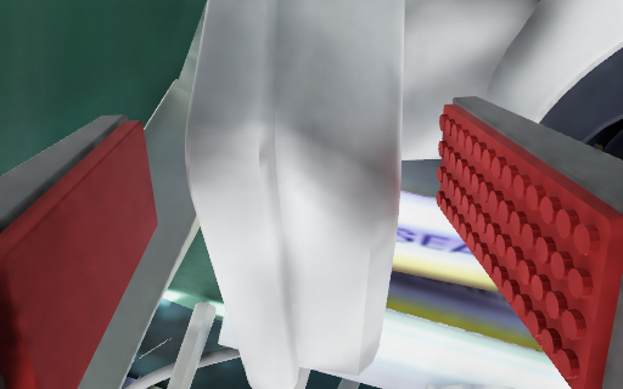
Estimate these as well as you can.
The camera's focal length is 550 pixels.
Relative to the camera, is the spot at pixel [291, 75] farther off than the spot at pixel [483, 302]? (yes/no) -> No.
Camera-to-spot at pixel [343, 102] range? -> 106 mm.
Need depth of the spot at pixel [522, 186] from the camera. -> 69 mm.
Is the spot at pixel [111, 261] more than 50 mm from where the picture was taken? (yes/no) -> Yes.
